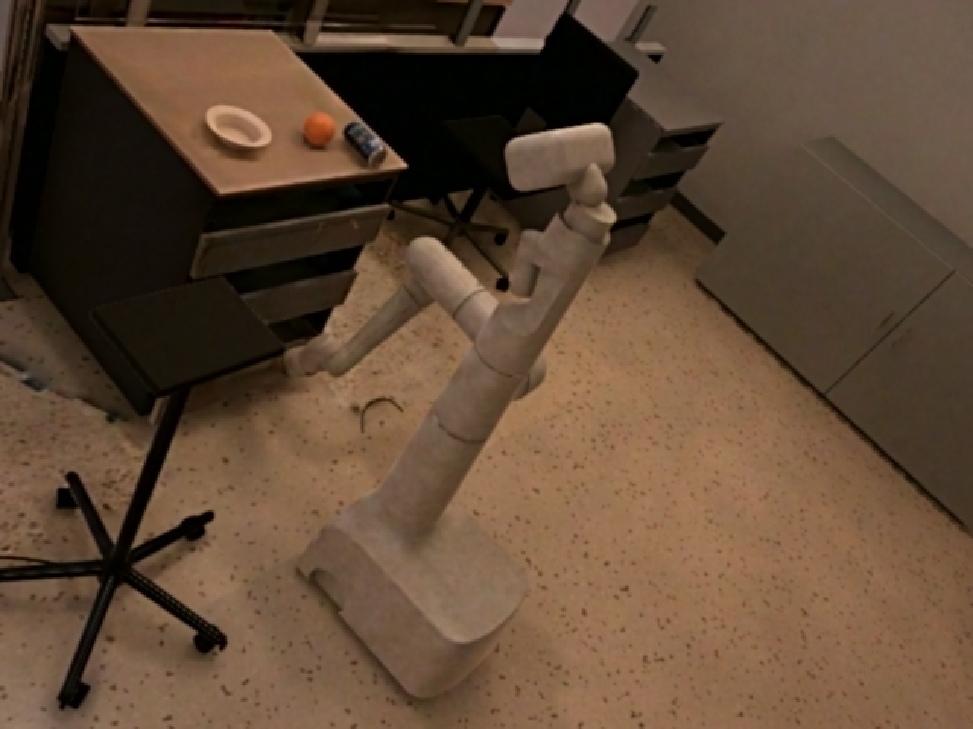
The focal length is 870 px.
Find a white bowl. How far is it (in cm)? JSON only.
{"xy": [237, 123], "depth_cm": 209.3}
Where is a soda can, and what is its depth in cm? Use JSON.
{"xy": [374, 148], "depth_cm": 223.0}
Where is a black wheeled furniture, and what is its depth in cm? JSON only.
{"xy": [167, 334], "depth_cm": 131.4}
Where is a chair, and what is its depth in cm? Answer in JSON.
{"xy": [573, 52], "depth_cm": 344.0}
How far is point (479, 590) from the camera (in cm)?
219.8
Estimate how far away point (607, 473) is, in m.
3.198
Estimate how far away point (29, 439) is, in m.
2.214
